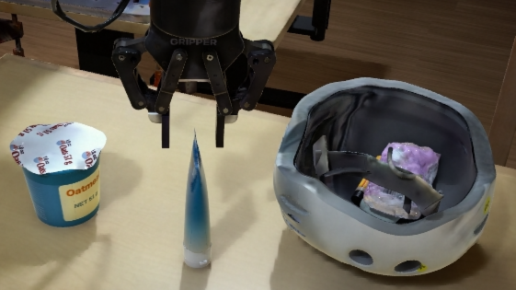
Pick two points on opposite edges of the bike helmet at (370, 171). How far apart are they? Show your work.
Actual size ≈ 20.7 cm
Endpoints: (281, 141), (490, 211)
Size in pixels = √((490 - 281)² + (211 - 141)²) = 220 px
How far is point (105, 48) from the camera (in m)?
1.24
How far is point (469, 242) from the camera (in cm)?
63.4
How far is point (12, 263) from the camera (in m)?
0.71
